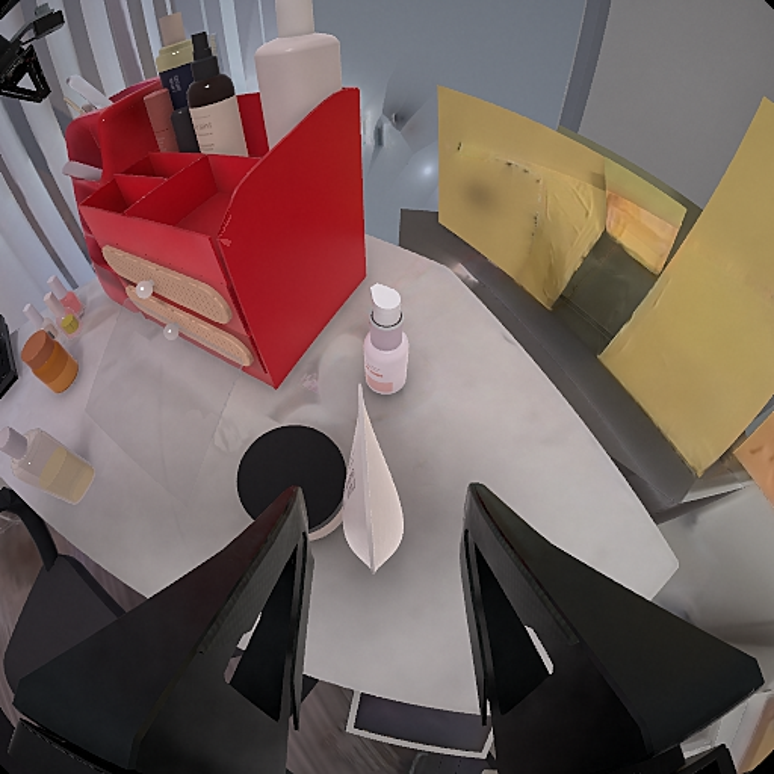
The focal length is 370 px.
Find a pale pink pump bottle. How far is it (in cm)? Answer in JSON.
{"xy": [381, 346], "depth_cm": 28.7}
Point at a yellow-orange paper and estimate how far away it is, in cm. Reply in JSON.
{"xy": [652, 212], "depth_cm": 37.1}
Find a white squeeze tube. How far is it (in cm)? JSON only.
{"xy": [363, 508], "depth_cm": 13.5}
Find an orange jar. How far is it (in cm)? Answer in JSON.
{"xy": [61, 362], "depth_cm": 31.7}
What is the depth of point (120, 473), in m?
0.29
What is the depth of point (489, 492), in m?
0.09
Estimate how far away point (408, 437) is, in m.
0.32
